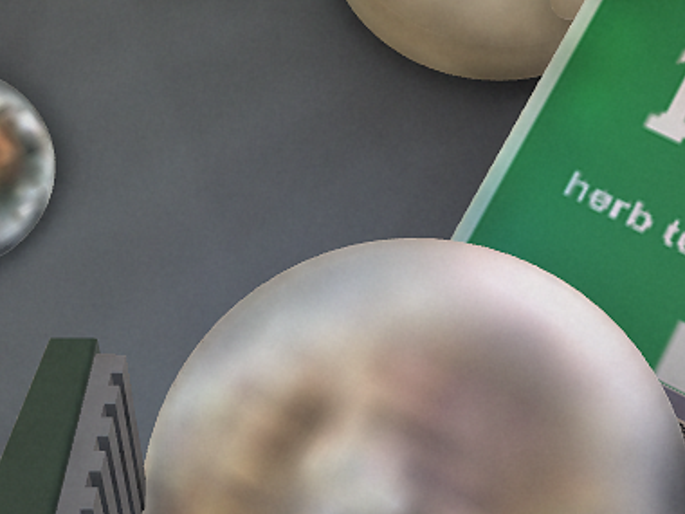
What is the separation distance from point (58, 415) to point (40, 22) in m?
0.189

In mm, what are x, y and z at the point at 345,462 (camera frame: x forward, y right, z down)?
(111, 0, 22)

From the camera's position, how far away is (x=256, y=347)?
0.114m

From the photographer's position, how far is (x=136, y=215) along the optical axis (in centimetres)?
24.6

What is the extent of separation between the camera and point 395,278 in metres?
0.115

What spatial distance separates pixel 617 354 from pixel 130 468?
53mm

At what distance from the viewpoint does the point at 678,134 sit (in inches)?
6.60

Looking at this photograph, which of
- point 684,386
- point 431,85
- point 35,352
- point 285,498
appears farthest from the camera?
point 431,85

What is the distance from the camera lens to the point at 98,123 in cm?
25.4

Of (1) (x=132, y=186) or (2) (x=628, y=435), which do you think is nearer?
(2) (x=628, y=435)

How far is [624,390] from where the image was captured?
11.2 cm

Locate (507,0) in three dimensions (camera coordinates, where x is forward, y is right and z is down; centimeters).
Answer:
(24.1, 3.7, -5.7)

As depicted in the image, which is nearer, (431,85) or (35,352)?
(35,352)

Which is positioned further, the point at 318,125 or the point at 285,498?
the point at 318,125

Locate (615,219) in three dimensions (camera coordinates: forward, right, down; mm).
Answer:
(163, 42, -6)

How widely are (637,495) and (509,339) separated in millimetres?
21

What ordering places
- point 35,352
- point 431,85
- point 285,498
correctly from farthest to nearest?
point 431,85, point 35,352, point 285,498

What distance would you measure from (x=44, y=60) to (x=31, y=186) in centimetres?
3.6

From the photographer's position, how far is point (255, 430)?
0.368 ft

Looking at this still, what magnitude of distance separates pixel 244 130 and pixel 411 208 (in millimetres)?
44

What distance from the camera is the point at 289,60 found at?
258mm

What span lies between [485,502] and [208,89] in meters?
0.167

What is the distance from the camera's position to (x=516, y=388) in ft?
0.367
